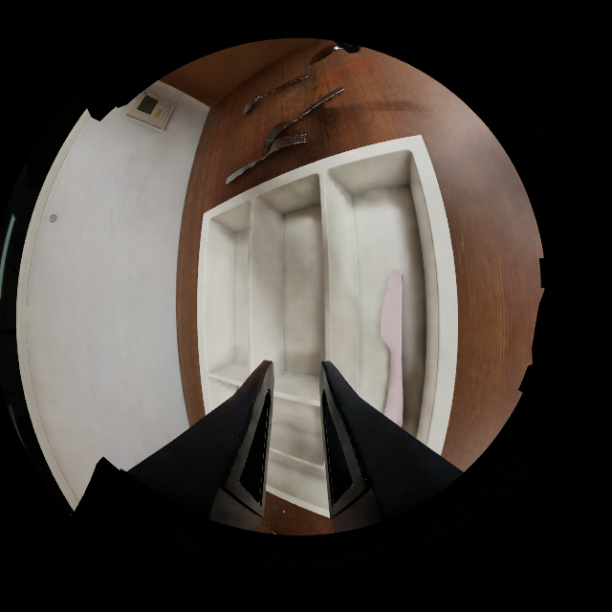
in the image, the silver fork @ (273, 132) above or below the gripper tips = above
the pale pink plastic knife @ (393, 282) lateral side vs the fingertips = right
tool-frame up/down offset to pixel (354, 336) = 5.8 centimeters down
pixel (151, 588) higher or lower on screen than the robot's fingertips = lower
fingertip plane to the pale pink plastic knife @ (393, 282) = 11.8 centimeters
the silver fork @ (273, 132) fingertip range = 39.1 centimeters
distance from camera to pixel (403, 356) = 20.3 centimeters
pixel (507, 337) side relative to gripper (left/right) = right
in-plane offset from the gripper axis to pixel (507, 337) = 20.3 centimeters right, 2.1 centimeters down
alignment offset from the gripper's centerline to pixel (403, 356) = 10.5 centimeters right, 6.5 centimeters down
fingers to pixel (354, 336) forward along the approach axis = 10.7 centimeters
